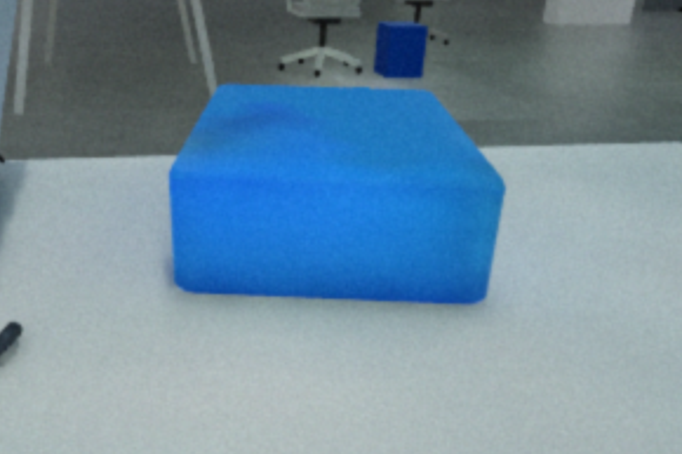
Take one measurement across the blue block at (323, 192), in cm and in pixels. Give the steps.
Physical span: about 19.2 cm
Opposite edges: (169, 186), (502, 199)
Apparent span = sqrt((502 - 169)^2 + (199 - 186)^2) = 333 px
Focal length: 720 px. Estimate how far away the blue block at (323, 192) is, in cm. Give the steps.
Depth = focal length * physical span / apparent span = 720 * 19.2 / 333 = 41.5 cm
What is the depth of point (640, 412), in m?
0.34
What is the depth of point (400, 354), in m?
0.39
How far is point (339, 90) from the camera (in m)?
0.65
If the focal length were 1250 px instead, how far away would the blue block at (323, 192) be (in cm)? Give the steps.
Depth = focal length * physical span / apparent span = 1250 * 19.2 / 333 = 72.1 cm
